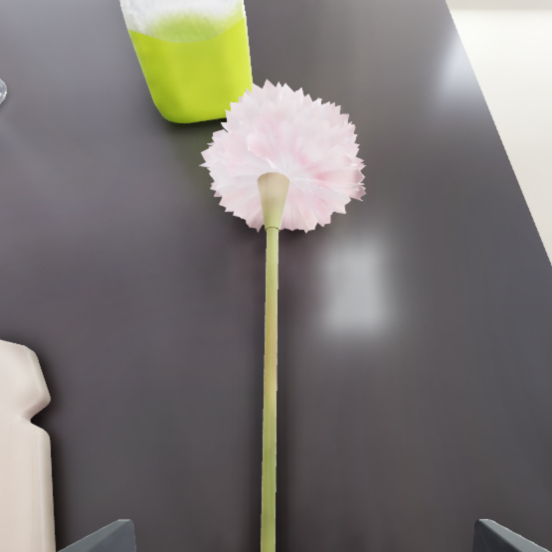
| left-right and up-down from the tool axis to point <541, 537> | right by 3.2 in / down by 1.6 in |
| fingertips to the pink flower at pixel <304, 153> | 5.1 in |
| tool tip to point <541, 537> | 4.1 in |
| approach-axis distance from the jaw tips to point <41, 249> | 5.0 in |
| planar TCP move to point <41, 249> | left by 5.3 in / up by 2.3 in |
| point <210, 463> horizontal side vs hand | left |
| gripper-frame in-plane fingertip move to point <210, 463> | left by 1.4 in / down by 0.8 in |
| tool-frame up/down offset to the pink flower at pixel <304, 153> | up by 3.7 in |
